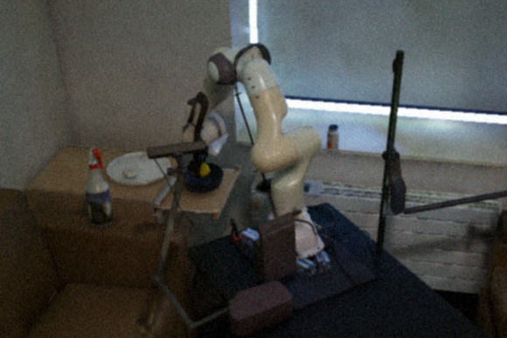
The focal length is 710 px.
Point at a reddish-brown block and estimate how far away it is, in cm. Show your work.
Pixel: (275, 307)
Opposite edges: (230, 318), (292, 295)
Apparent span = sqrt((292 - 230)^2 + (318 - 295)^2) = 66 px
Actual span ≈ 20.8 cm
Depth = focal length * actual span / apparent span = 710 * 20.8 / 66 = 223.8 cm
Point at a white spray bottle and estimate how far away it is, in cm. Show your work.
Pixel: (96, 210)
Opposite edges: (93, 169), (103, 225)
Apparent span = sqrt((103 - 93)^2 + (225 - 169)^2) = 57 px
Actual span ≈ 22.6 cm
Depth = focal length * actual span / apparent span = 710 * 22.6 / 57 = 281.5 cm
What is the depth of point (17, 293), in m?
2.54
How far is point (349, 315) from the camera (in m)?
2.22
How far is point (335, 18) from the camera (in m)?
3.13
